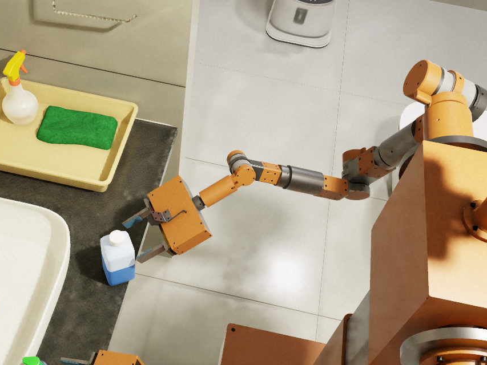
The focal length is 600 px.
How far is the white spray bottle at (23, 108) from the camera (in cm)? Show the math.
Physical size ~ 9.6 cm
Edge pixels: (6, 94), (34, 118)
Size in the image = sqrt((34 - 6)**2 + (118 - 94)**2) = 37 px
Depth = focal length * physical size / size in the image = 600 * 9.6 / 37 = 155.7 cm
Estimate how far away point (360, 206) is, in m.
2.57
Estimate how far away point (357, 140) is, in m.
2.79
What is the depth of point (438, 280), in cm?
77.6
